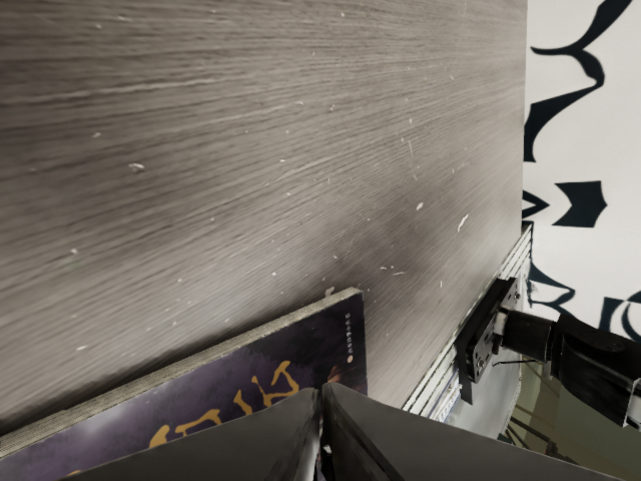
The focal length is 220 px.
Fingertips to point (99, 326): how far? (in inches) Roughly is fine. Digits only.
4
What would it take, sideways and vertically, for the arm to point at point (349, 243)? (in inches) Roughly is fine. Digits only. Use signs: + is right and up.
[1, 2]
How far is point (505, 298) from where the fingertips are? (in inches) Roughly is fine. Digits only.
17
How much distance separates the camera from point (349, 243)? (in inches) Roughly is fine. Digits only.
7
